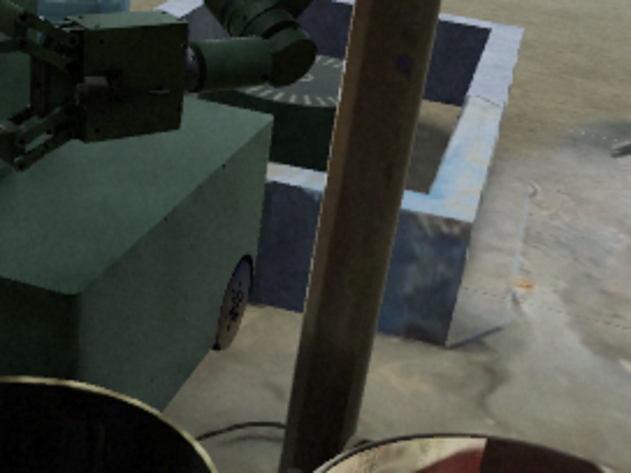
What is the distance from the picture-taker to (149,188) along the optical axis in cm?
114.2

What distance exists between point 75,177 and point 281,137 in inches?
36.02

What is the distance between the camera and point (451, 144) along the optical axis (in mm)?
1804

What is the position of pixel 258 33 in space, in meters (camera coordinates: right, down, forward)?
(-0.051, -0.182, 0.984)

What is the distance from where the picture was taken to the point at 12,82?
1.12 metres

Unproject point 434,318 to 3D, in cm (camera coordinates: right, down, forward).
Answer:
(17.2, 12.0, 157.9)

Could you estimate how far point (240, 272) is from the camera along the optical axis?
4.699 ft

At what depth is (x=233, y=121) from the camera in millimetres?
1375

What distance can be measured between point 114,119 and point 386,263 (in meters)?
0.25

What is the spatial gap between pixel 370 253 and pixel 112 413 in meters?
0.26

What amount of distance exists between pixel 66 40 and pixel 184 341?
1.679ft

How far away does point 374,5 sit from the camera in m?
0.76

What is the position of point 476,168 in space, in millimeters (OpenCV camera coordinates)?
(250, -106, 1718)

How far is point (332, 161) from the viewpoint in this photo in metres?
0.81

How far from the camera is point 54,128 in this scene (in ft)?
2.77

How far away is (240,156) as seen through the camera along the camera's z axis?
4.261ft

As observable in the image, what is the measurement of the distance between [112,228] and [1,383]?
0.22 metres
